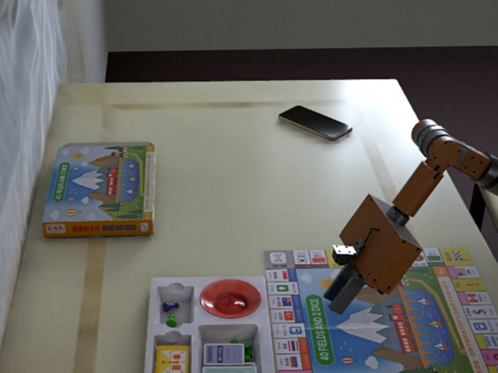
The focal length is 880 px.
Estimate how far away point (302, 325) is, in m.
1.436
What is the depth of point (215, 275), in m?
1.547
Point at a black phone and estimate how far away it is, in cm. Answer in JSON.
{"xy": [305, 117], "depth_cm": 204.6}
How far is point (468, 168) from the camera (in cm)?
136.9
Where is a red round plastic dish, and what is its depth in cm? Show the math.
Position in the image: (222, 292)
Opposite edges: (199, 298), (261, 298)
Apparent span = 261 − 199 = 62 px
Real span ≈ 10.2 cm
Distance from the camera = focal length × real span / apparent span = 880 × 10.2 / 62 = 144.8 cm
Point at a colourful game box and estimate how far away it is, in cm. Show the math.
Position in the image: (90, 204)
Opposite edges: (49, 189), (154, 189)
Apparent span = 154 − 49 = 105 px
Real span ≈ 20.4 cm
Distance from the camera = focal length × real span / apparent span = 880 × 20.4 / 105 = 171.0 cm
